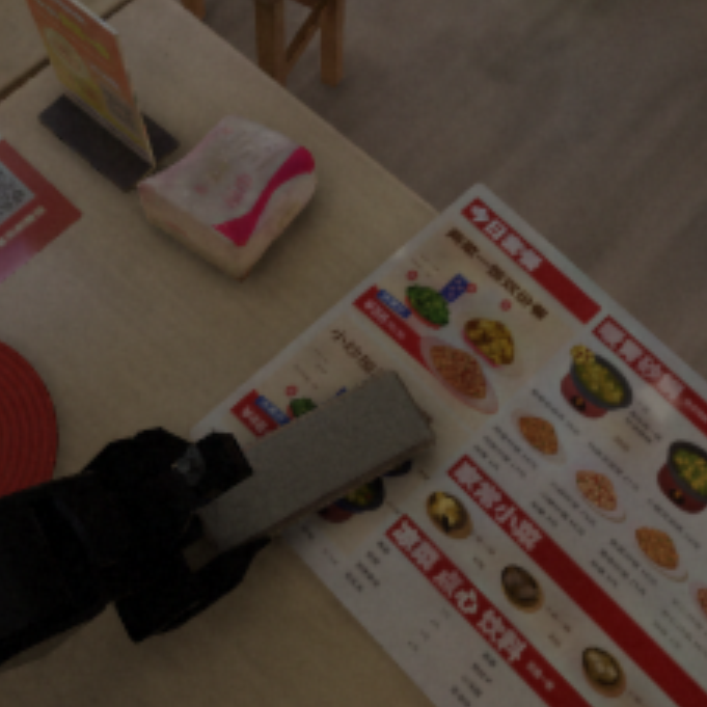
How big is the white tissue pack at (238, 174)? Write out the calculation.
True size ~ 10.4 cm
Opposite edges: (183, 242), (274, 131)
Apparent size = sqrt((274 - 183)**2 + (242 - 131)**2) = 144 px
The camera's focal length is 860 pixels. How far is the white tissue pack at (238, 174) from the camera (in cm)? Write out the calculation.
Depth = focal length * true size / apparent size = 860 * 10.4 / 144 = 62.1 cm
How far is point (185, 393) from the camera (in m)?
0.605
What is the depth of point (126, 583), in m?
0.456
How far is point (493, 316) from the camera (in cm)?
63.2
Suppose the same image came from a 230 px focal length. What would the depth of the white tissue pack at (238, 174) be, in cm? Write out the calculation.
Depth = focal length * true size / apparent size = 230 * 10.4 / 144 = 16.6 cm
